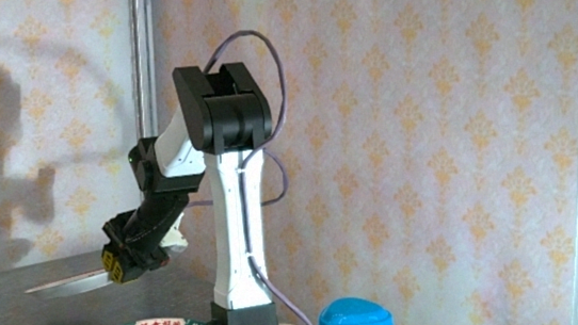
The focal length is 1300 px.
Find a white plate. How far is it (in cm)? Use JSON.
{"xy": [99, 278], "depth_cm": 197.2}
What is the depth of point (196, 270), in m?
2.378
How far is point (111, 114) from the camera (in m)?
2.349
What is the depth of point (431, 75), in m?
1.749
